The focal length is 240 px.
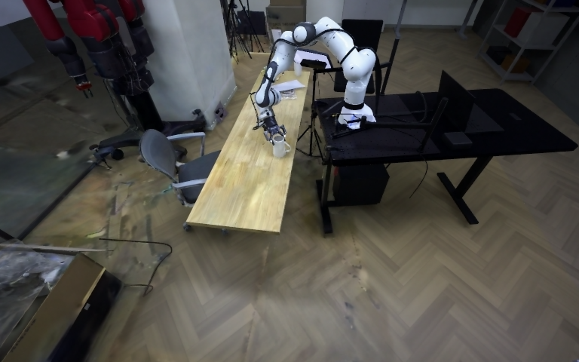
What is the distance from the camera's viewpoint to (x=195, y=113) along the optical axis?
290.6cm

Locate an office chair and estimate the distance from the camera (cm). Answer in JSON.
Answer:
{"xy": [191, 188], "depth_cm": 179.0}

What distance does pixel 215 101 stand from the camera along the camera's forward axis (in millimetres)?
3090

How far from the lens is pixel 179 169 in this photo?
192.9 centimetres

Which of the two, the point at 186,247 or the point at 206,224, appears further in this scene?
the point at 186,247

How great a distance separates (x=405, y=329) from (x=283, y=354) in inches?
30.53

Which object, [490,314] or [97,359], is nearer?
[97,359]

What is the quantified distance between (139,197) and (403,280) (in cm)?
238.2

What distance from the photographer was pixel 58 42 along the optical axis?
1.629 m

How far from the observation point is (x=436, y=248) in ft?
6.269

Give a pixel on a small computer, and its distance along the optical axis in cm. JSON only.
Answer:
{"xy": [454, 142], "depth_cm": 134.2}

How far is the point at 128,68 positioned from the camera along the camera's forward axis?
1.975 metres

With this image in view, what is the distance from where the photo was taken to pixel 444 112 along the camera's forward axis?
1604mm

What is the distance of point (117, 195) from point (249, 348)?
1.860m

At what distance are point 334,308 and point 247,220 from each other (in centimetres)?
88.6

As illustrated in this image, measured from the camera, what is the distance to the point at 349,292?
170.4cm

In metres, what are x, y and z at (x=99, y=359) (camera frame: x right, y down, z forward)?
(-1.141, 1.073, 1.473)

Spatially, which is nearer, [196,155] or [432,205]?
[432,205]

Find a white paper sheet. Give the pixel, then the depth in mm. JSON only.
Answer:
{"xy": [288, 84], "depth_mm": 2327}

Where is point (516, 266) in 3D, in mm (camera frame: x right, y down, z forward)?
(1672, 629, 1801)

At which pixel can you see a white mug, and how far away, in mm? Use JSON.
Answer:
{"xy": [277, 148], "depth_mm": 1594}
